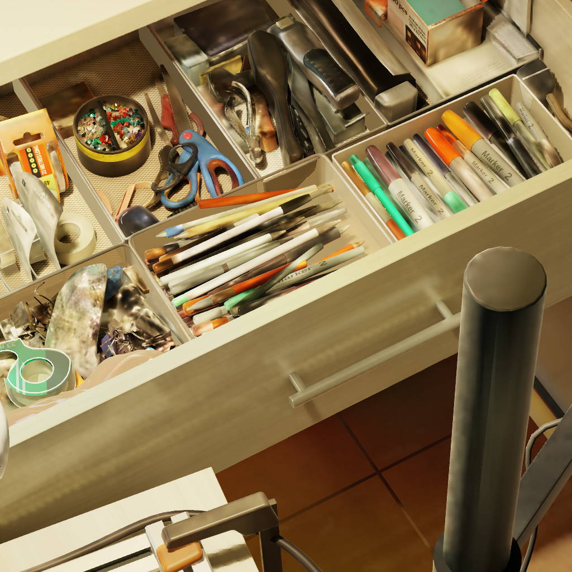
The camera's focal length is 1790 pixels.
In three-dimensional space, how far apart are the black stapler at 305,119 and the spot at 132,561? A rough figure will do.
58 centimetres

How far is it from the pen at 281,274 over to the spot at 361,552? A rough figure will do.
78 centimetres

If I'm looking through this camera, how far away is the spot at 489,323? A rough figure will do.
81 centimetres

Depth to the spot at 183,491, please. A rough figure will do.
163 centimetres

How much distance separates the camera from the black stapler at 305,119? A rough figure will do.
192 centimetres

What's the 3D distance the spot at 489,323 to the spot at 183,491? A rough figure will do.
86 centimetres

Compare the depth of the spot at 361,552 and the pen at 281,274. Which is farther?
The spot at 361,552

